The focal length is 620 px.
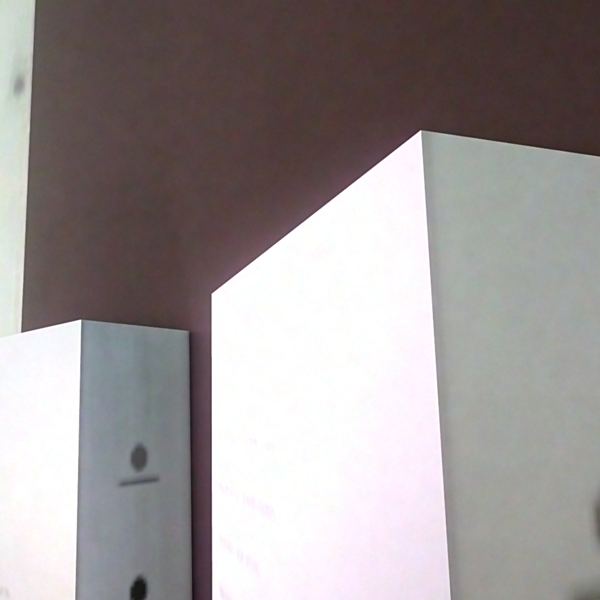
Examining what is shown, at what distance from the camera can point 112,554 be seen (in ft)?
0.464

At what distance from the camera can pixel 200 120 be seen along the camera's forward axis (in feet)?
0.589

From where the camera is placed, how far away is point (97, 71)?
0.714 feet

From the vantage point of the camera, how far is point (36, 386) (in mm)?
153

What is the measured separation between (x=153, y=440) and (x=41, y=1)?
19.7 cm

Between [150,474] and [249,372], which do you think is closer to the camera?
[249,372]

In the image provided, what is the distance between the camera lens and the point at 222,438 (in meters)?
0.112

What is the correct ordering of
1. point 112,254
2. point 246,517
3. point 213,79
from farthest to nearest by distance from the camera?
point 112,254 → point 213,79 → point 246,517

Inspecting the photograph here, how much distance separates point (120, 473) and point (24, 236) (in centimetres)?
13.1

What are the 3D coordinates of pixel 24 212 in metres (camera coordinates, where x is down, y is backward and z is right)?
(-0.035, -0.241, -0.109)

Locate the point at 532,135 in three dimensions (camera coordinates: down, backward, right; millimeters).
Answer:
(-31, -119, 44)

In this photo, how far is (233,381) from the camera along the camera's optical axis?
0.349 feet

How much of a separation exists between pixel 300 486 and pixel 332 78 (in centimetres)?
10.8

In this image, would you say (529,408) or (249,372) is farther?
(249,372)

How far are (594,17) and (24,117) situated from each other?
217 millimetres

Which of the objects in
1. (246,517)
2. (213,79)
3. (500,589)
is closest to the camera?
(500,589)

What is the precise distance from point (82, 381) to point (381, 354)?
4.08 inches

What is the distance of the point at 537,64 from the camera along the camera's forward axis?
0.393ft

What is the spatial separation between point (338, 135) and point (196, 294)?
59 millimetres

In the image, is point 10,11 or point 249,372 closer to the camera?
point 249,372

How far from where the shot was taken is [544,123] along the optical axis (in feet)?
0.386

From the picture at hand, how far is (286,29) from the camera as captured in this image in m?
0.162

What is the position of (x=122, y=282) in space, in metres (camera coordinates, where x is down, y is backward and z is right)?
(-0.006, -0.194, -0.056)
